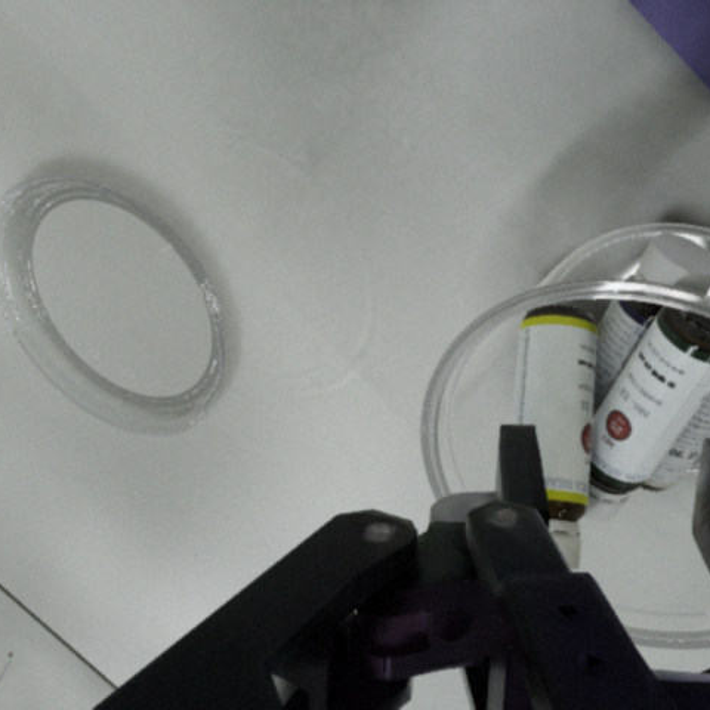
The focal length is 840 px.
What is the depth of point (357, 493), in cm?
36.8
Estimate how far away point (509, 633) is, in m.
0.10
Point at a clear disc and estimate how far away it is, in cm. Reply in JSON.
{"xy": [139, 348], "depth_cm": 37.3}
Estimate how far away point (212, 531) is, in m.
0.42
